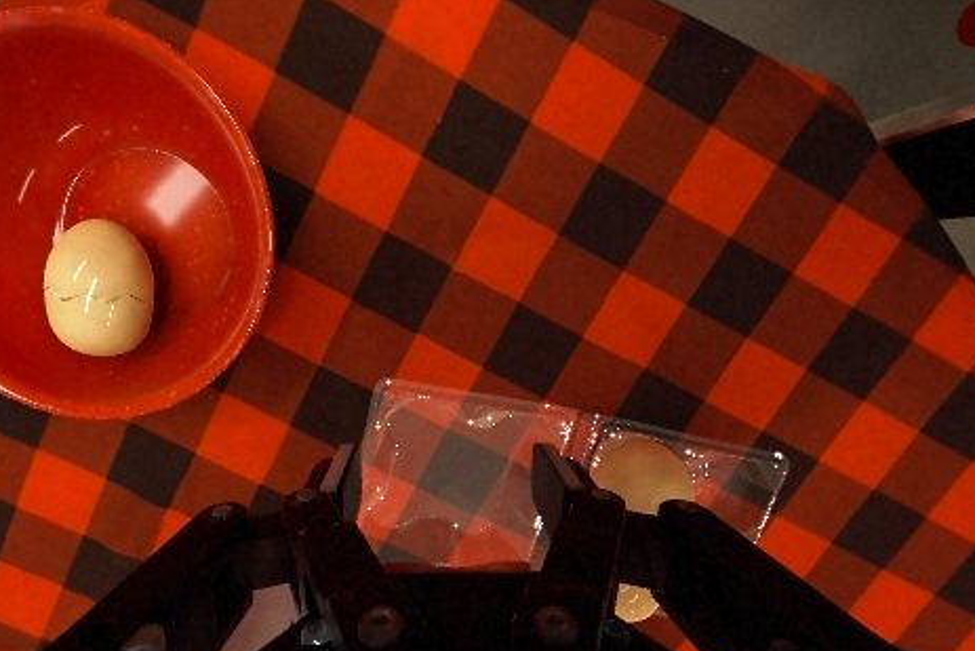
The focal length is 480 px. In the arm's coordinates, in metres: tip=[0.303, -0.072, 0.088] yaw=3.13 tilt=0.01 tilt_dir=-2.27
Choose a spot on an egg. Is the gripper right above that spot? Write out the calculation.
Egg: at (104, 277)
Spot straight below the gripper: (439, 406)
Offset right in the picture ≈ -0.152 m
Offset up in the picture ≈ 0.066 m
Picture right, in the arm's axes = (cos(yaw), sin(yaw)) = (cos(3.13), sin(3.13)) = (-1.000, 0.012)
Picture up, in the arm's axes = (-sin(yaw), cos(yaw)) = (-0.012, -1.000)
Move = offset right · picture right + offset up · picture up = -0.152 · (-1.000, 0.012) + 0.066 · (-0.012, -1.000) = (0.151, -0.068) m
Goal = tip + move = (0.303, -0.072) + (0.151, -0.068) = (0.454, -0.140) m
Distance to move = √(0.151² + (-0.068)²) = 0.166 m
Lined up (within 0.02 m)? 0.166 ≥ 0.02, so no
